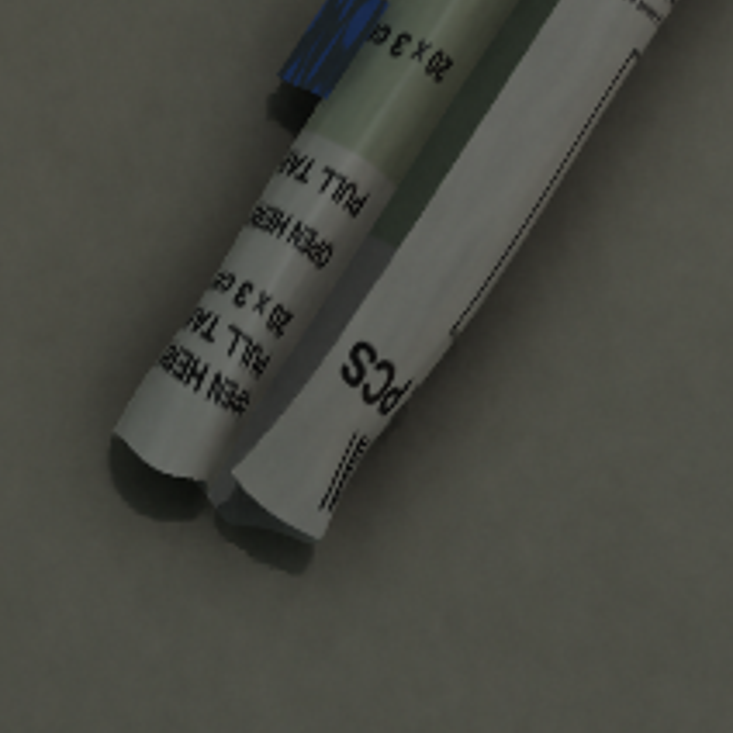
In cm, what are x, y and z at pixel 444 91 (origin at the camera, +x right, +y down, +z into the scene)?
(0.8, -2.8, 46.6)

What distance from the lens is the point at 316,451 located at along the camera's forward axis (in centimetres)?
45.6

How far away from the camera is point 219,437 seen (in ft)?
1.496

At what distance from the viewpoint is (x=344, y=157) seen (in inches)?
18.17

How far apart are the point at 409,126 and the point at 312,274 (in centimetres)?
1.8

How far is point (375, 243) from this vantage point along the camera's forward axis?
1.549 ft

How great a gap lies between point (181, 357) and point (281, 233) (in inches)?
0.64

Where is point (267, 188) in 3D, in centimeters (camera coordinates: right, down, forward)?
(-1.0, -1.8, 46.5)

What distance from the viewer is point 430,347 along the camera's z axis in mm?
460

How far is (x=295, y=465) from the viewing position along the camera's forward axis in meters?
0.456

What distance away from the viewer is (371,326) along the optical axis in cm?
45.7

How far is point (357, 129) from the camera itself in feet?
1.517
